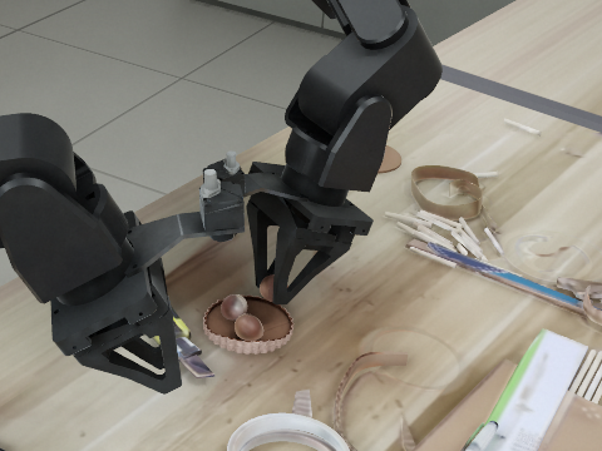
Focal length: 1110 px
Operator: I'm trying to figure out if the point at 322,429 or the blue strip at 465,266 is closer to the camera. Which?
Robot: The point at 322,429 is closer to the camera.
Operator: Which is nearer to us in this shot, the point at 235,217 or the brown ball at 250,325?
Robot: The point at 235,217, by the look of it.
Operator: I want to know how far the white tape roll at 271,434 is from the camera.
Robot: The camera is 83.8 cm from the white tape roll at 271,434.
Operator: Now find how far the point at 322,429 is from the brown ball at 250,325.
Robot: My estimate is 13.6 cm.
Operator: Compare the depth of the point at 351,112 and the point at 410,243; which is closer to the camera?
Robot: Closer: the point at 351,112
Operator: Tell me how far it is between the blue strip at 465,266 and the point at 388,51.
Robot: Roughly 28.6 cm in a straight line.
